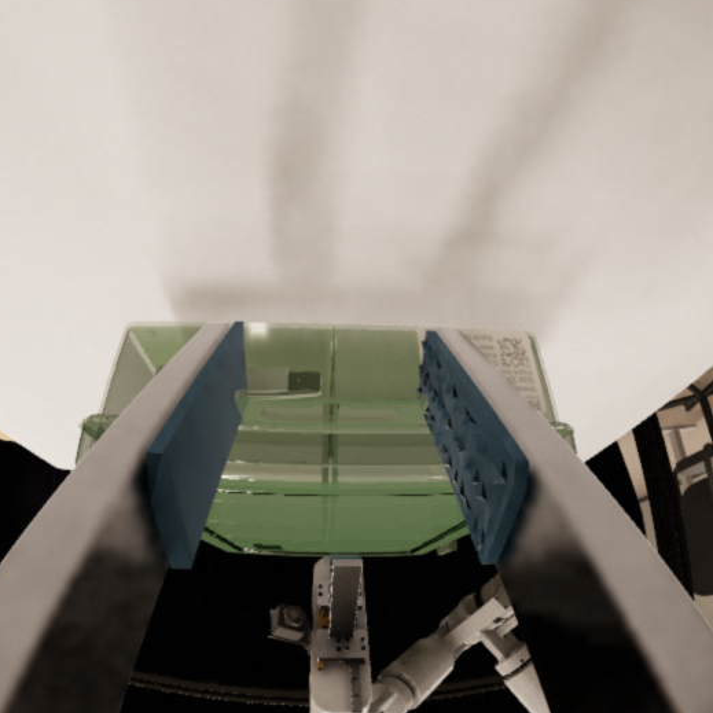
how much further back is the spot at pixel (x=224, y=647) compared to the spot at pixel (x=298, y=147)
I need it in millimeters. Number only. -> 822
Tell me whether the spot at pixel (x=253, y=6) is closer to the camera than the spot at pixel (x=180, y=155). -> Yes.
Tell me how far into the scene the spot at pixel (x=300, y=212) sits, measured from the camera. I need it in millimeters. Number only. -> 110
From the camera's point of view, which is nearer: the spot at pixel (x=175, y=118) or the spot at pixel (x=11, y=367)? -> spot at pixel (x=175, y=118)
